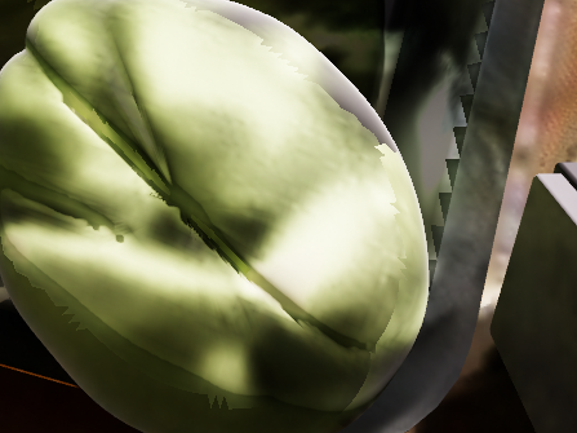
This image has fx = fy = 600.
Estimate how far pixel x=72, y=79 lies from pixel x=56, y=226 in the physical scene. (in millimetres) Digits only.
17
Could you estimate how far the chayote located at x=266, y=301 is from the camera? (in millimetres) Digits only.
66
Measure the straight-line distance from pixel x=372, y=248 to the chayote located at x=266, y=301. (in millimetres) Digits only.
14
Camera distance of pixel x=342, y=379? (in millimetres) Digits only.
71
